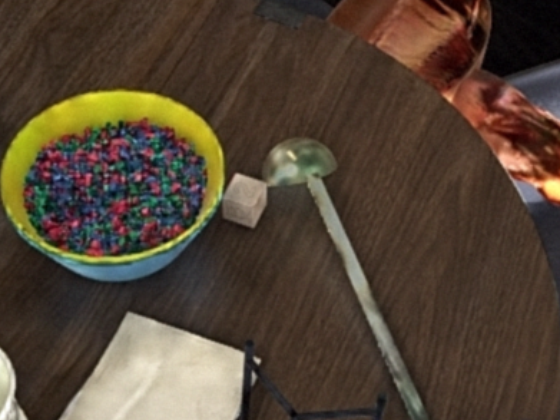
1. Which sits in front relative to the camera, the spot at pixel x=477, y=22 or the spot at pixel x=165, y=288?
The spot at pixel x=165, y=288
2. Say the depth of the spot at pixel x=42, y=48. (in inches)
Around 43.2in
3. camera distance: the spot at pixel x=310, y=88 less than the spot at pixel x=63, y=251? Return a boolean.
False
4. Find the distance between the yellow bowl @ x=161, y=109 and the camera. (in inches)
Around 38.0in
